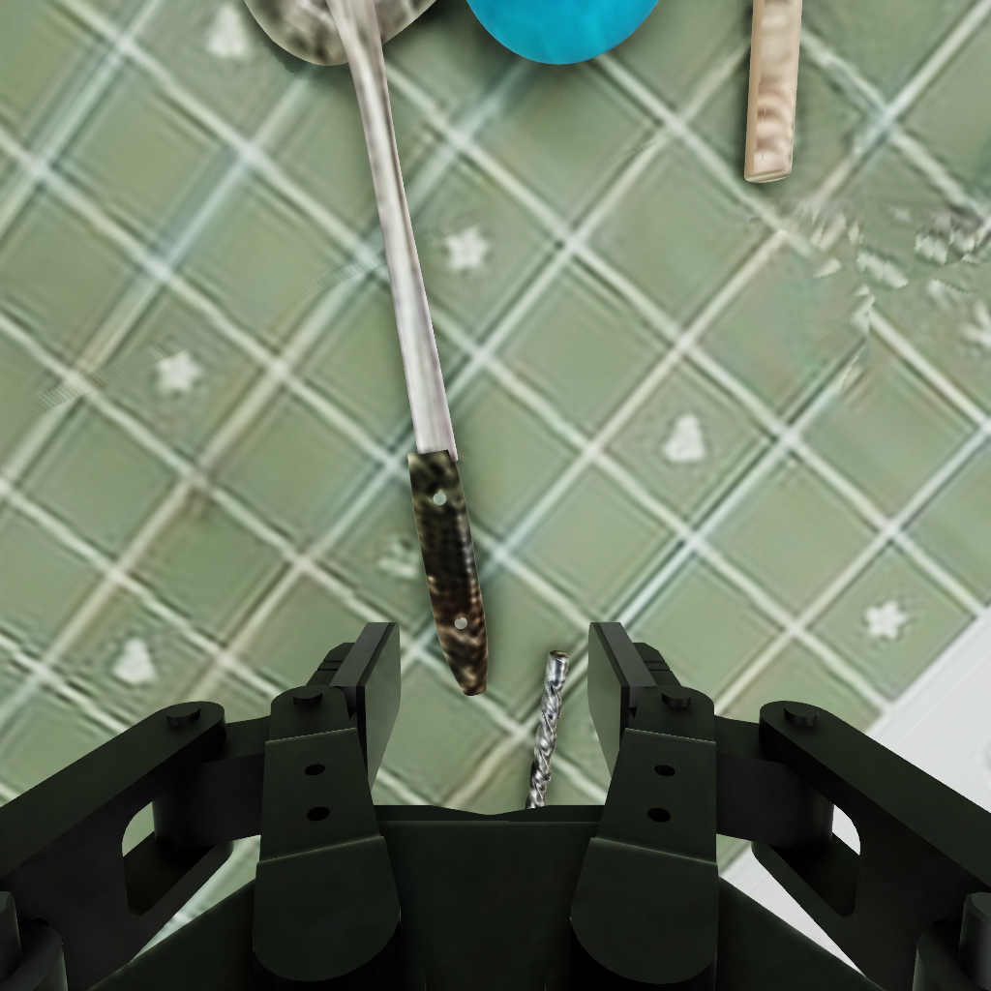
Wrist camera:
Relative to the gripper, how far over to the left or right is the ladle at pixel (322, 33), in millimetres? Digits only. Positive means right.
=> -49
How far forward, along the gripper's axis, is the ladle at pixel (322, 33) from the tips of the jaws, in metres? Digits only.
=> 0.062
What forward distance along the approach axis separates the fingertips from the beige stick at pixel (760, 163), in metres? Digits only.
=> 0.072
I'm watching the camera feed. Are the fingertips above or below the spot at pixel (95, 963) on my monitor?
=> Above.
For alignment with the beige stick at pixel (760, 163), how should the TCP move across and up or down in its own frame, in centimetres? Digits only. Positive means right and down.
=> (8.2, -13.3)
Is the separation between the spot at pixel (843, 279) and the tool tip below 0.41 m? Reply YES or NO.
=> YES.
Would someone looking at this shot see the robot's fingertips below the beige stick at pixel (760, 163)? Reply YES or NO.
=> YES.
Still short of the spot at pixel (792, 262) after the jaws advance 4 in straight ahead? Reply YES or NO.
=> NO.
